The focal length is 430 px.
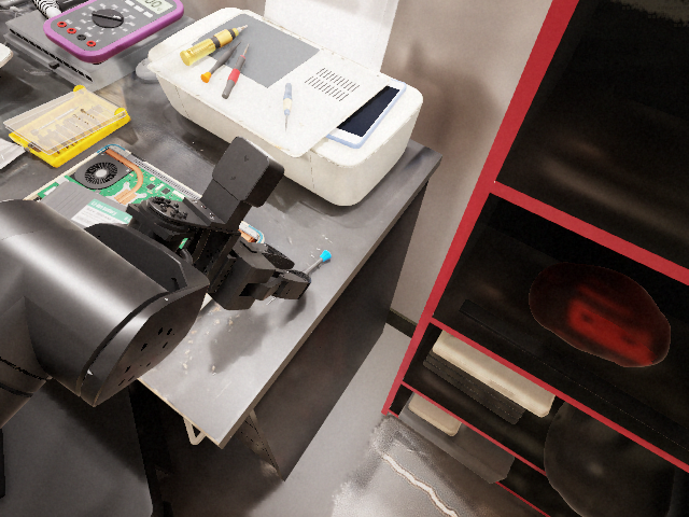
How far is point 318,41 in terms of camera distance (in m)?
0.725

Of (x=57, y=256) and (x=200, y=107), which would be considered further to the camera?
(x=200, y=107)

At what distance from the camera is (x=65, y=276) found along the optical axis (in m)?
0.235

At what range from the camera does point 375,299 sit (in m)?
0.969

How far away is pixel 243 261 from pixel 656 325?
607mm

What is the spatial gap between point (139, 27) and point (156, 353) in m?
0.804

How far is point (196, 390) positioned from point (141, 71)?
2.137 feet

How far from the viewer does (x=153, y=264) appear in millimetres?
311

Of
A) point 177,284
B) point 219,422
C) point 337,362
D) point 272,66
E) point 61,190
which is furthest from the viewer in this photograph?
point 337,362

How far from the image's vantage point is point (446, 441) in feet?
3.572

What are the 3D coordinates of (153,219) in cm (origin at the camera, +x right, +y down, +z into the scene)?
(-14.4, -3.0, 32.4)

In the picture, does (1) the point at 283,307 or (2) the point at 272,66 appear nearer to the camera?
(1) the point at 283,307

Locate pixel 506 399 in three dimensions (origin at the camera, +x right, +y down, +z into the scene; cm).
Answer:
(34.2, 29.6, 90.6)

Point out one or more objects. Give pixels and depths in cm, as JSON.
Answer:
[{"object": "red bag", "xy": [577, 311], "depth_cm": 64.3}, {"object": "yellow bit case", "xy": [73, 115], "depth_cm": 73.4}, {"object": "white vented panel", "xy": [311, 114], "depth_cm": 62.7}]

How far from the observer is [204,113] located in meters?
0.713

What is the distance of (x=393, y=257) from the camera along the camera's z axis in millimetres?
909

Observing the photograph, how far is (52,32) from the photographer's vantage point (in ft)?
2.567

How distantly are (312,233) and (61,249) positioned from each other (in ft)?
1.411
